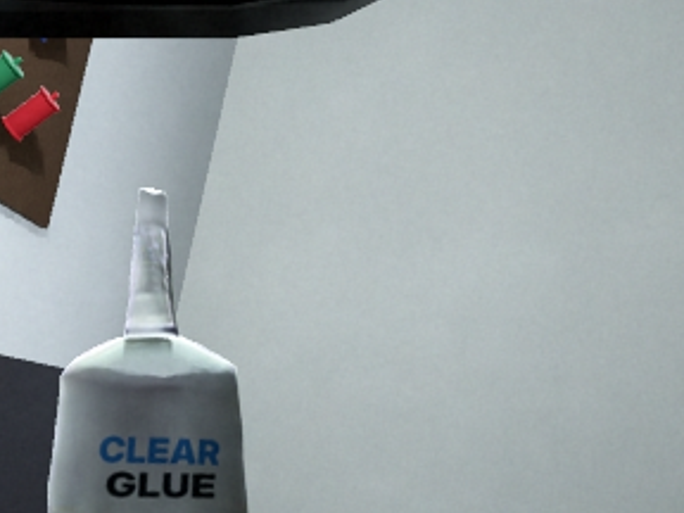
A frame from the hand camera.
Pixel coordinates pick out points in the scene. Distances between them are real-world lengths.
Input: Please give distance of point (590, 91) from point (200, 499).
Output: Approx. 1.42 metres
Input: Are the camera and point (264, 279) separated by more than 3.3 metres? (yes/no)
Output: No
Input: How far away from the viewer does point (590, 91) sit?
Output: Approx. 1.51 metres
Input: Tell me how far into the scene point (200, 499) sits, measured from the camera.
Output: Approx. 0.18 metres
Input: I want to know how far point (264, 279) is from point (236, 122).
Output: Approx. 0.30 metres
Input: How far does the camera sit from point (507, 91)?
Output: Approx. 1.53 metres
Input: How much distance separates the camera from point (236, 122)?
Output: Approx. 1.60 metres
